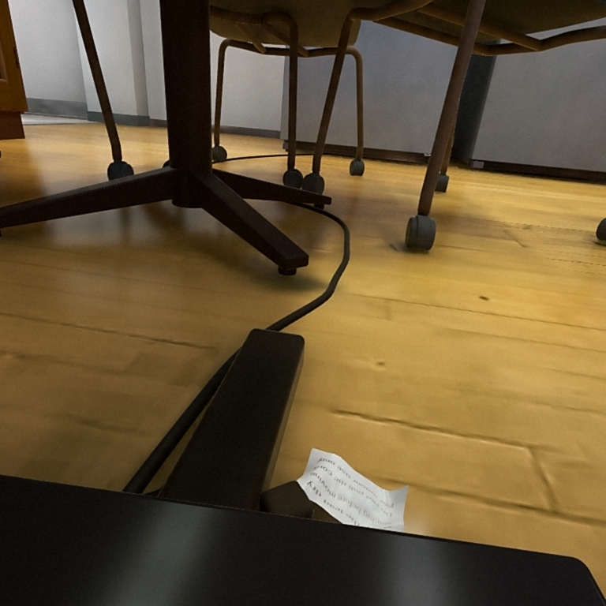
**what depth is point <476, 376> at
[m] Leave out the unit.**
0.369

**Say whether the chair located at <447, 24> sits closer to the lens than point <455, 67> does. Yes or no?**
No

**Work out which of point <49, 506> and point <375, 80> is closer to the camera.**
point <49, 506>

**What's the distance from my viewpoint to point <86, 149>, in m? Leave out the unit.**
1.574

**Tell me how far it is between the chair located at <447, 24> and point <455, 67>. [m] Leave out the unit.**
0.338

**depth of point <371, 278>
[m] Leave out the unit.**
0.572

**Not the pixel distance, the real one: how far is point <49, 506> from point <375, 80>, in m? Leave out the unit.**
2.133

